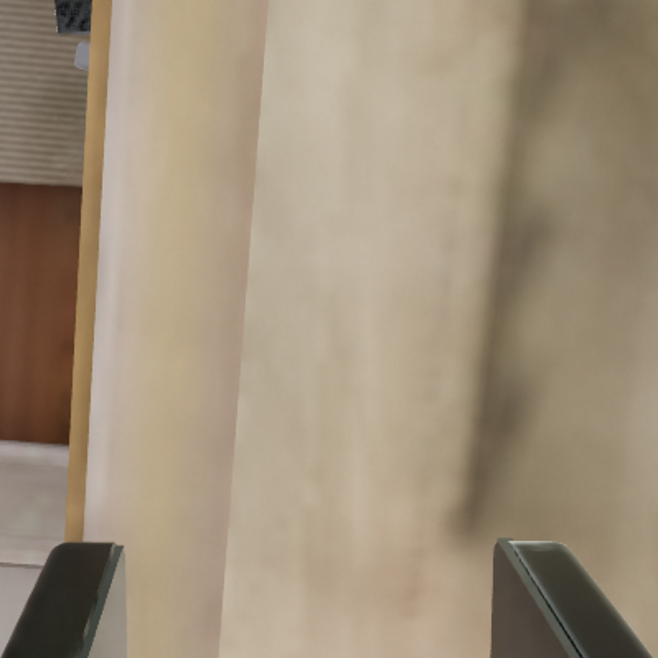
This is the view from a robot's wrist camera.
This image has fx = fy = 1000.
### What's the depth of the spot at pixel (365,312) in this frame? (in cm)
29.2 centimeters

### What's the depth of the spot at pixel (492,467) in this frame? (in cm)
30.7 centimeters

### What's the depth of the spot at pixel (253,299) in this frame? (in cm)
28.7 centimeters

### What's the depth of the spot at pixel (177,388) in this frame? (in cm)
11.5 centimeters

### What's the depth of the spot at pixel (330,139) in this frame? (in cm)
27.9 centimeters

